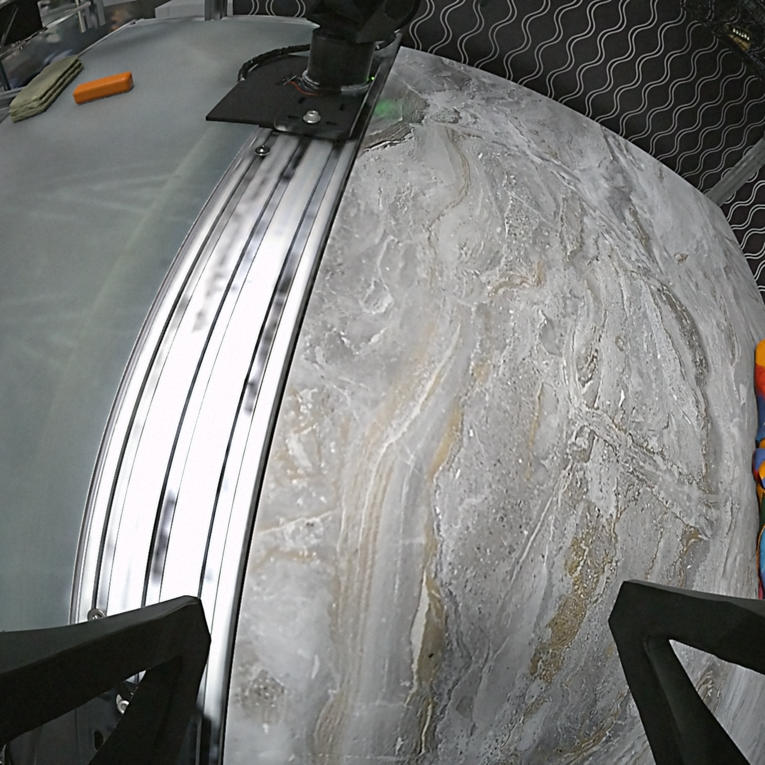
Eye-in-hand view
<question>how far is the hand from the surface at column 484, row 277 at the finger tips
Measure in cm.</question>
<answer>24.7</answer>
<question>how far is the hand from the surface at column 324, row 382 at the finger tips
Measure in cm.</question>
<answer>16.1</answer>
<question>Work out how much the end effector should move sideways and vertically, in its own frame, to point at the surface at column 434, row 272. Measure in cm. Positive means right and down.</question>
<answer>(2.9, -11.2)</answer>
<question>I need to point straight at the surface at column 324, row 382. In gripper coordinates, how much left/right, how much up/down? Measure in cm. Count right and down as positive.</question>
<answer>(-4.0, -4.0)</answer>
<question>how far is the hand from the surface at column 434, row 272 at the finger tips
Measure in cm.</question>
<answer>23.2</answer>
